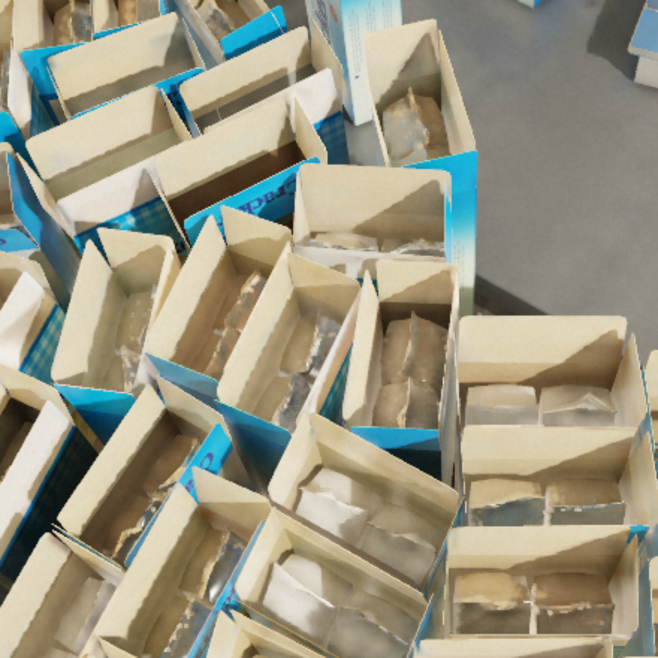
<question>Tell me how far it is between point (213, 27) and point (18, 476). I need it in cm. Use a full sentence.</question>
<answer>Taking depth into account, point (213, 27) and point (18, 476) are 42.1 cm apart.</answer>
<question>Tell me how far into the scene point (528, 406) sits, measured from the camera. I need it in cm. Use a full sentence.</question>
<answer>Seen from the camera, point (528, 406) lies at a depth of 81.4 cm.</answer>
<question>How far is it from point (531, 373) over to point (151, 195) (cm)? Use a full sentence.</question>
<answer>Measured point to point, point (531, 373) and point (151, 195) are 30.9 cm apart.</answer>
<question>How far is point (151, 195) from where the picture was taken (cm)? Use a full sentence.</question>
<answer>Measured from the camera, point (151, 195) is 89.8 cm away.</answer>
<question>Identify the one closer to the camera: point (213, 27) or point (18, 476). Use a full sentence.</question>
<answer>Between point (213, 27) and point (18, 476), the one closer to the camera is point (18, 476).</answer>
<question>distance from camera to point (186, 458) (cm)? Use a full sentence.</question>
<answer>Measured from the camera, point (186, 458) is 82.0 cm away.</answer>
